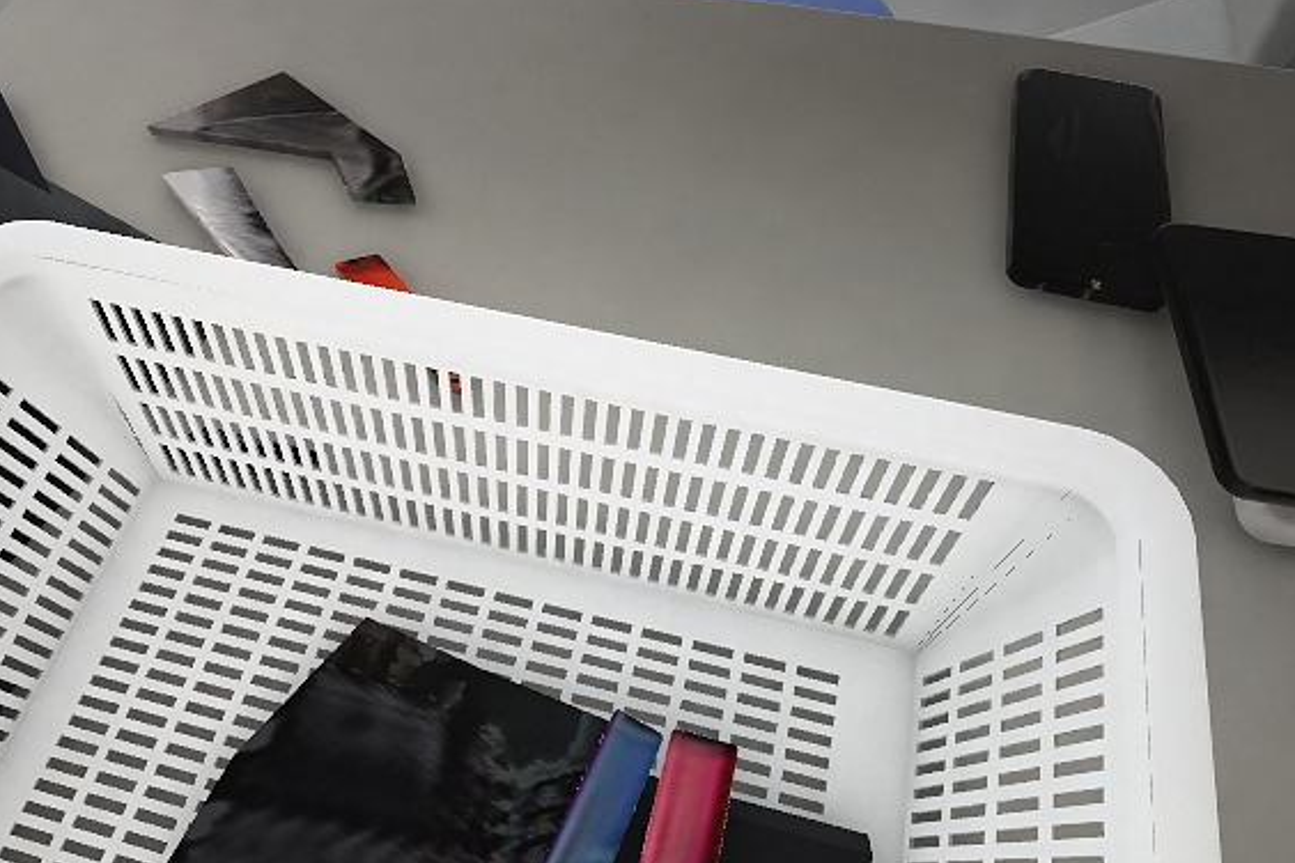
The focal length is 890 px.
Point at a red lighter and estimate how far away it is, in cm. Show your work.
Position in the image: (687, 763)
Edge pixels: (652, 816), (723, 829)
Apparent span = √((723 − 652)² + (829 − 816)²) = 72 px
Actual span ≈ 2.2 cm
Depth = focal length × actual span ÷ apparent span = 890 × 2.2 ÷ 72 = 27.2 cm
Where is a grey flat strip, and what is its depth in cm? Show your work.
Position in the image: (219, 207)
Edge pixels: (211, 238), (254, 202)
Apparent span = √((254 − 211)² + (238 − 202)²) = 56 px
Actual span ≈ 2.9 cm
Depth = focal length × actual span ÷ apparent span = 890 × 2.9 ÷ 56 = 46.1 cm
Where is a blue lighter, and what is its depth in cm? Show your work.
Position in the image: (593, 841)
Edge pixels: (569, 807), (624, 834)
Apparent span = √((624 − 569)² + (834 − 807)²) = 61 px
Actual span ≈ 1.9 cm
Depth = focal length × actual span ÷ apparent span = 890 × 1.9 ÷ 61 = 27.7 cm
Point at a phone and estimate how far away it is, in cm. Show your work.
Position in the image: (1107, 198)
Edge pixels: (1008, 185), (1170, 193)
Apparent span = √((1170 − 1008)² + (193 − 185)²) = 162 px
Actual span ≈ 7.8 cm
Depth = focal length × actual span ÷ apparent span = 890 × 7.8 ÷ 162 = 42.9 cm
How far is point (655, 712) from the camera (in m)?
0.326
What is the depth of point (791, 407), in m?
0.257
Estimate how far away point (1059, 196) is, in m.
0.441
